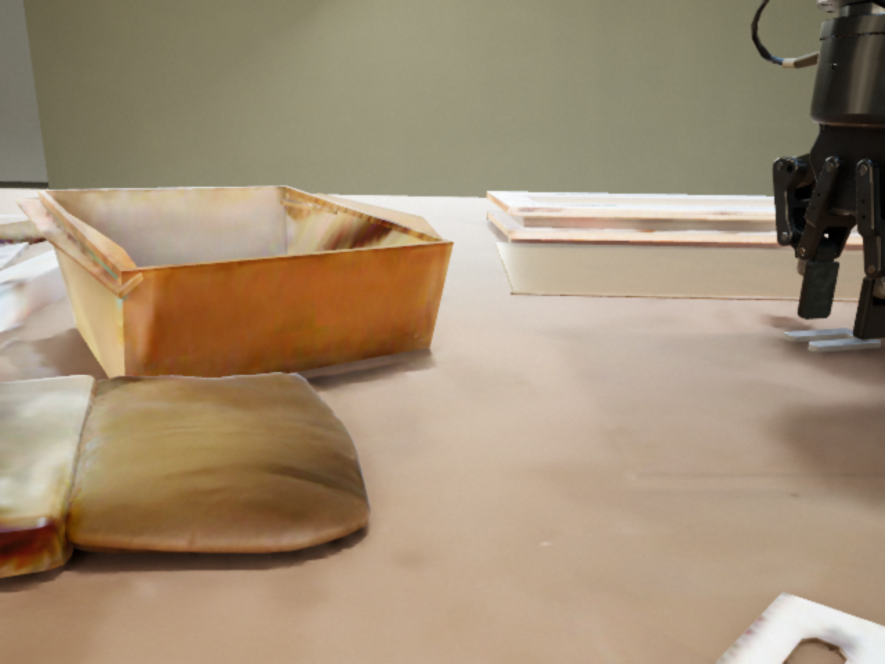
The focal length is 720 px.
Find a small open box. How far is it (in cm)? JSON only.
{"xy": [226, 278], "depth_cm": 33.4}
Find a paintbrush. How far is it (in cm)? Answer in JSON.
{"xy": [181, 446], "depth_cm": 25.7}
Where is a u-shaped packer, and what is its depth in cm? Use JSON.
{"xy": [845, 335], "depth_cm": 47.4}
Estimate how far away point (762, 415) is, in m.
0.35
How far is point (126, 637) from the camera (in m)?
0.20
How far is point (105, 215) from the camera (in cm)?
43.3
